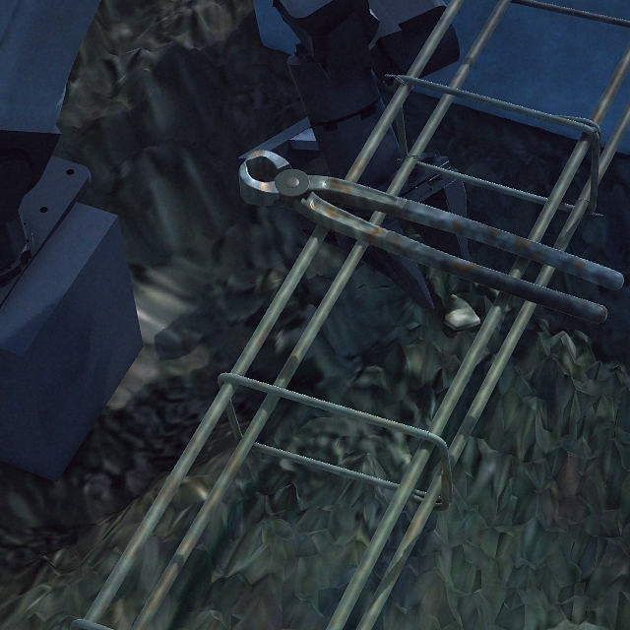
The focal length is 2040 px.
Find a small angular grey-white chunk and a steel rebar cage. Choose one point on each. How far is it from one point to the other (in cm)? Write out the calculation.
Small angular grey-white chunk: at (455, 316), depth: about 155.1 cm
Steel rebar cage: at (161, 590), depth: about 122.0 cm
Difference in the image plane: about 25.7 cm
Depth difference = 155.1 - 122.0 = 33.1 cm
Distance = sqrt(difference in the image plane^2 + depth difference^2) = sqrt(25.7^2 + 33.1^2) = 41.9 cm
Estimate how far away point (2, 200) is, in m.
1.39
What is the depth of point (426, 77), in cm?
174.4
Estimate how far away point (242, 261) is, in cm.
163.8
